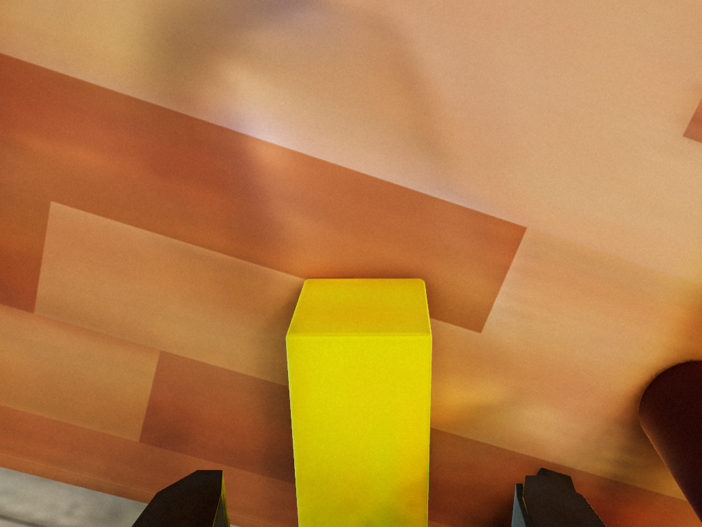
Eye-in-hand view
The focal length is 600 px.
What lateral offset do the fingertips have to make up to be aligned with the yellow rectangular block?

Left 3 mm

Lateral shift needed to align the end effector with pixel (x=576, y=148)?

Right 45 mm

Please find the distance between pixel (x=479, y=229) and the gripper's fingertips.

68 mm

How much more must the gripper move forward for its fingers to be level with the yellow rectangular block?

18 mm

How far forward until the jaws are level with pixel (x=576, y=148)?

47 mm

